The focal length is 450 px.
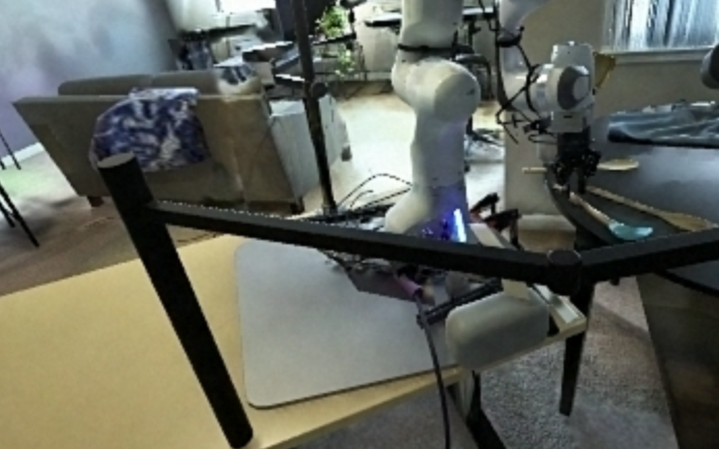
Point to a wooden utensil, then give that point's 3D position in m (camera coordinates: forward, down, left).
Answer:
[703,224], at (0.911, -0.001, -0.730)

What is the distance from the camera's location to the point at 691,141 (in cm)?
119.9

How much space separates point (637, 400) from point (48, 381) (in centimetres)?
156.6

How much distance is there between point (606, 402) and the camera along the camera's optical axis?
1433 millimetres

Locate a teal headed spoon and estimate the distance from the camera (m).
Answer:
(616, 228), 0.948 m

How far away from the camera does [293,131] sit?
8.399 ft

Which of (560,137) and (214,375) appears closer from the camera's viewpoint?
(214,375)

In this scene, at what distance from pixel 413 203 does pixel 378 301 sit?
0.693 feet

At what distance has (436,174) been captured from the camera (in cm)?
88.8

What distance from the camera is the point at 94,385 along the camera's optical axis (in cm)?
88.3

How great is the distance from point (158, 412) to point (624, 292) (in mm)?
1731

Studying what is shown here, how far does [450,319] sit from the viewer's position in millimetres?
731

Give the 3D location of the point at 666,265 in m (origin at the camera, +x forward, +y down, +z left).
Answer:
(0.315, 0.029, -0.223)

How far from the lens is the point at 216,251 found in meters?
1.201

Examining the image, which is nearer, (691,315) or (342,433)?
(342,433)

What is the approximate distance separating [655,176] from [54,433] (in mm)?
1379

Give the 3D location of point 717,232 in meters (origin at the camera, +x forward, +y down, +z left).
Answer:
(0.316, 0.006, -0.264)

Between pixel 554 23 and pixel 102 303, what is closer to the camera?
pixel 102 303

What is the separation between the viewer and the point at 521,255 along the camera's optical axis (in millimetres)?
332
